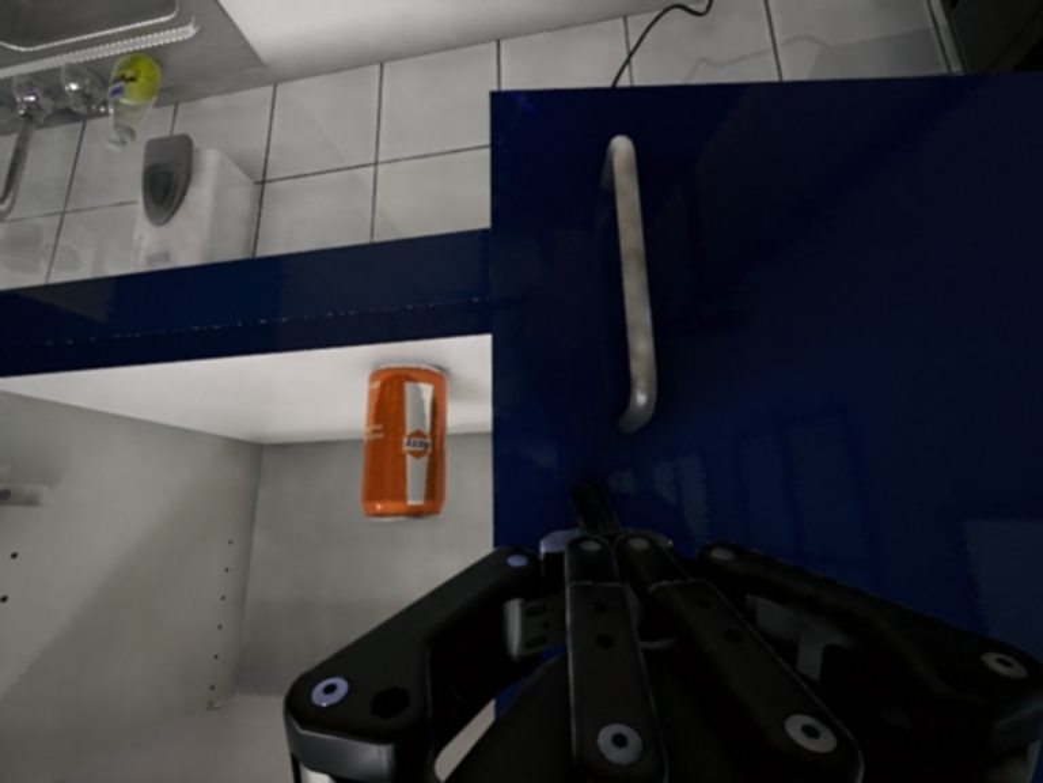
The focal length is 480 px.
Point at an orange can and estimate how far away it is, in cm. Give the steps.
Pixel: (414, 477)
Edge pixels: (403, 519), (405, 363)
Size in the image = √((405 − 403)² + (519 − 363)²) = 156 px
Physical size ≈ 10.3 cm
Depth = focal length × physical size / size in the image = 480 × 10.3 / 156 = 31.7 cm
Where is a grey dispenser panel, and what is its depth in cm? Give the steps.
Pixel: (170, 184)
Edge pixels: (141, 176), (189, 182)
Size in the image = √((189 − 141)² + (182 − 176)²) = 48 px
Physical size ≈ 7.4 cm
Depth = focal length × physical size / size in the image = 480 × 7.4 / 48 = 74.0 cm
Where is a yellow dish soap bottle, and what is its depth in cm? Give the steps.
Pixel: (125, 86)
Edge pixels: (117, 151), (141, 54)
Size in the image = √((141 − 117)² + (151 − 54)²) = 100 px
Physical size ≈ 16.3 cm
Depth = focal length × physical size / size in the image = 480 × 16.3 / 100 = 78.2 cm
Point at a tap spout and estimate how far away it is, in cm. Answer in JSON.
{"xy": [22, 133], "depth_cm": 81.8}
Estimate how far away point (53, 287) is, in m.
0.364
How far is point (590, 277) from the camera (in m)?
0.192
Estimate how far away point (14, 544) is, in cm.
38.4
